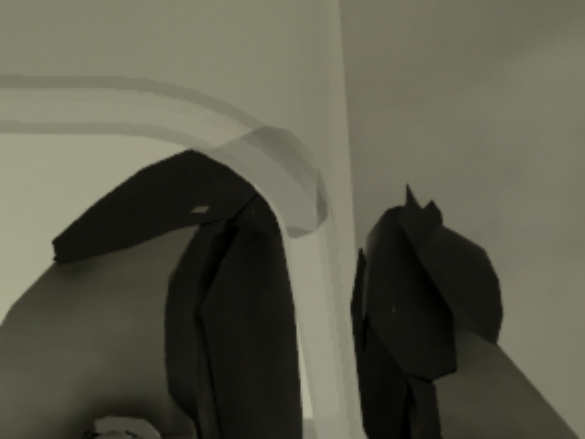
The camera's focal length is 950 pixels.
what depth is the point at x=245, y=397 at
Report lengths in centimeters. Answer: The point at x=245, y=397 lies at roughly 10.3 centimetres from the camera.
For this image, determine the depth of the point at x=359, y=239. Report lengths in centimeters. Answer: Judging by eye, the point at x=359, y=239 is 22.1 centimetres from the camera.
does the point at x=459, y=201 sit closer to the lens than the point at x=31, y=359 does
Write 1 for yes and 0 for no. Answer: 0
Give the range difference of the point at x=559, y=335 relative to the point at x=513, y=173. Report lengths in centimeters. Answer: From the camera, the point at x=559, y=335 is more distant than the point at x=513, y=173 by 4.1 centimetres.
